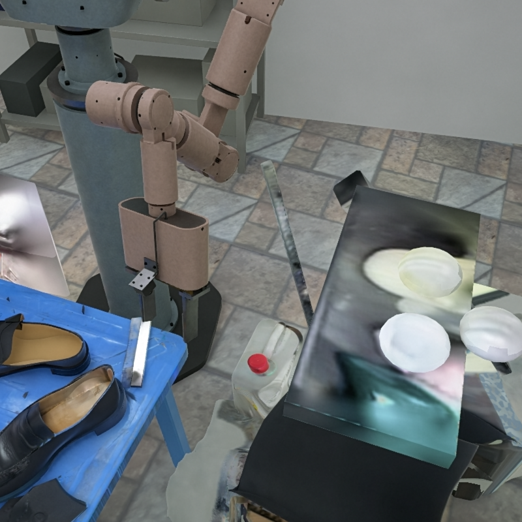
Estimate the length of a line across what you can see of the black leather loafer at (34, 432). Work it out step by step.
True span: about 9.7 cm
Edge pixels: (20, 412), (54, 459)
Span in pixels = sqrt((54 - 20)^2 + (459 - 412)^2) = 58 px
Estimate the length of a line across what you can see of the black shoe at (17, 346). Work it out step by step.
True span: about 10.8 cm
Edge pixels: (17, 313), (18, 372)
Span in pixels = sqrt((18 - 17)^2 + (372 - 313)^2) = 59 px
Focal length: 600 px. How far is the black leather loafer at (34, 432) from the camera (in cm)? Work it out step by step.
Distance = focal length * true span / span in pixels = 600 * 9.7 / 58 = 100.3 cm
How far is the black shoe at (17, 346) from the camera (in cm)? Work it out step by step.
Distance = focal length * true span / span in pixels = 600 * 10.8 / 59 = 109.8 cm
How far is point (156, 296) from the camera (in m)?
1.653
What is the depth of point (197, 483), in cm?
129.1
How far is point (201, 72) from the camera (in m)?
2.345
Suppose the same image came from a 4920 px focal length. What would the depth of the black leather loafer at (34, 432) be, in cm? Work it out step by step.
Distance = focal length * true span / span in pixels = 4920 * 9.7 / 58 = 822.8 cm
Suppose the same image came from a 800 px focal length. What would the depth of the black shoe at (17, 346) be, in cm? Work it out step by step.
Distance = focal length * true span / span in pixels = 800 * 10.8 / 59 = 146.4 cm
